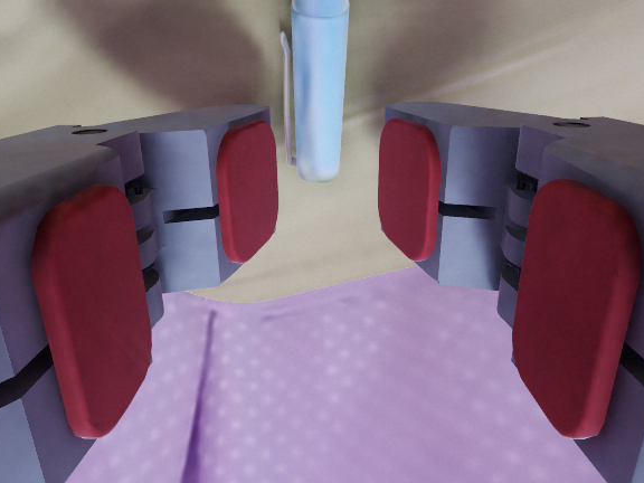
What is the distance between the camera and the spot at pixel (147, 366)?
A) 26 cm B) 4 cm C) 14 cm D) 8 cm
D)
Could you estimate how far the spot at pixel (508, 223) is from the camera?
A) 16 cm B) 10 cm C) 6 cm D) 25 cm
B)
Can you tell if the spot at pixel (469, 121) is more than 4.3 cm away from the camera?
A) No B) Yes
B)
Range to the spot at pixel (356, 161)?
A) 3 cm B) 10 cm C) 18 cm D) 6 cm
C)
